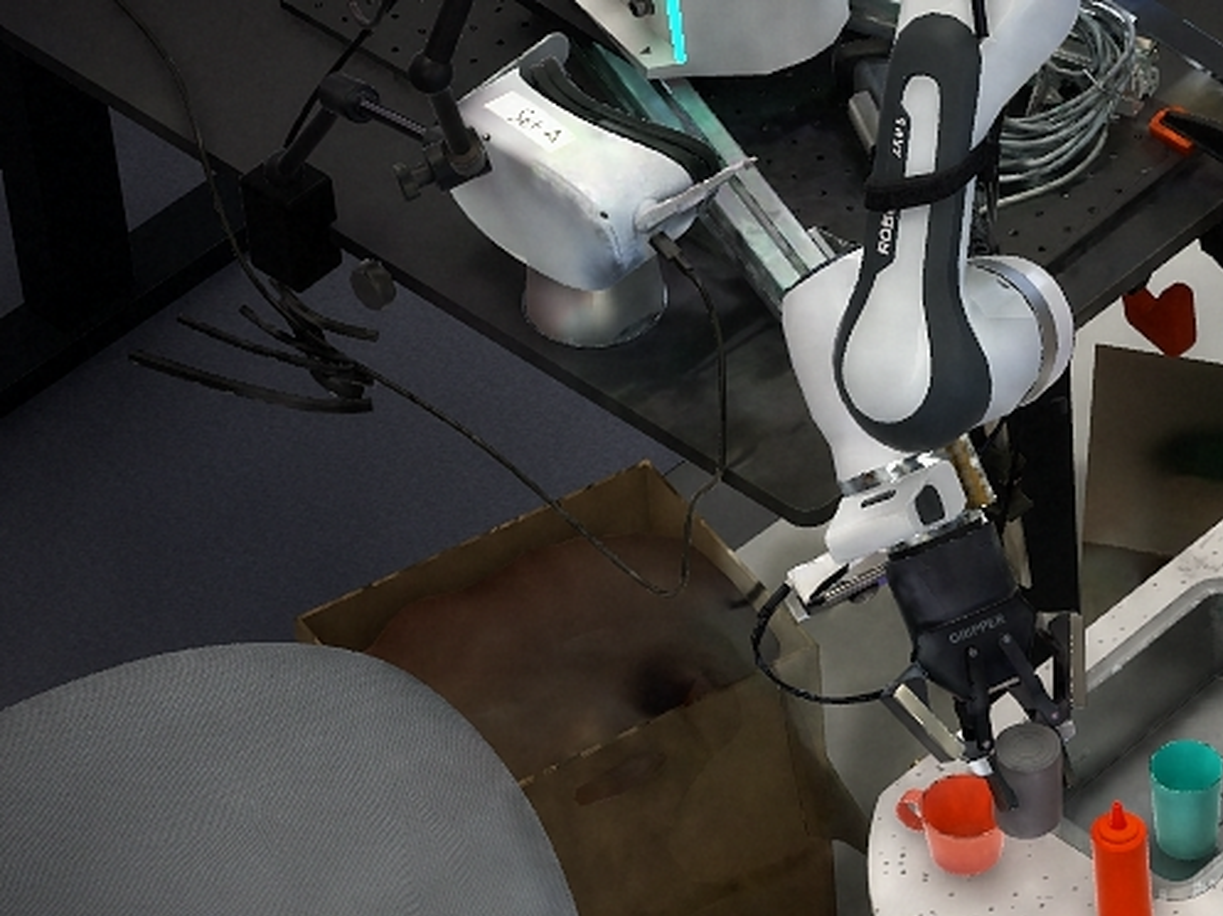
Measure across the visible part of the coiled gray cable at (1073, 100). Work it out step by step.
Real size ≈ 13.2 cm
Endpoints: (1022, 179), (1129, 16)
Size in pixels = √((1129 − 1022)² + (179 − 16)²) = 195 px
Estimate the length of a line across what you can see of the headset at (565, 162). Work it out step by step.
Real size ≈ 16.9 cm
Endpoints: (464, 98), (680, 236)
Size in pixels = √((680 − 464)² + (236 − 98)²) = 256 px
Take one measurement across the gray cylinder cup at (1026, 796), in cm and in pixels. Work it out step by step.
Real size ≈ 7.4 cm
Endpoints: (1026, 722), (1026, 839)
Size in pixels = 839 − 722 = 117 px
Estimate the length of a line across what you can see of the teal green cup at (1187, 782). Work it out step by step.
Real size ≈ 7.6 cm
Endpoints: (1187, 741), (1187, 859)
Size in pixels = 859 − 741 = 118 px
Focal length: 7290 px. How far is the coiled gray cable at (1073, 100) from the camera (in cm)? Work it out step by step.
Distance = focal length × real size ÷ size in pixels = 7290 × 13.2 ÷ 195 = 493.5 cm
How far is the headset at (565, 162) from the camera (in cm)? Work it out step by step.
Distance = focal length × real size ÷ size in pixels = 7290 × 16.9 ÷ 256 = 481.3 cm
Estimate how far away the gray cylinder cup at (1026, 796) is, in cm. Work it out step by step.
Distance = focal length × real size ÷ size in pixels = 7290 × 7.4 ÷ 117 = 461.1 cm
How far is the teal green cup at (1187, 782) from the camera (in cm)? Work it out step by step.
Distance = focal length × real size ÷ size in pixels = 7290 × 7.6 ÷ 118 = 469.5 cm
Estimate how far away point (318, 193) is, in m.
4.847
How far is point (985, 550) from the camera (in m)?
4.482
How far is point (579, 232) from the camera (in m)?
4.671
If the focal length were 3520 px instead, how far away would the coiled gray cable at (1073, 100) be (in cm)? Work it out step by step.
Distance = focal length × real size ÷ size in pixels = 3520 × 13.2 ÷ 195 = 238.3 cm
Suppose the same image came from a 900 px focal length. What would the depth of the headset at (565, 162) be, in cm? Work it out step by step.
Distance = focal length × real size ÷ size in pixels = 900 × 16.9 ÷ 256 = 59.4 cm
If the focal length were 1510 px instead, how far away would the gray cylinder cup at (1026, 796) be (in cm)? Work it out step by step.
Distance = focal length × real size ÷ size in pixels = 1510 × 7.4 ÷ 117 = 95.5 cm
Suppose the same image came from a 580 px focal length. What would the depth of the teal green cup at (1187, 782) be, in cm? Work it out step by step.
Distance = focal length × real size ÷ size in pixels = 580 × 7.6 ÷ 118 = 37.4 cm
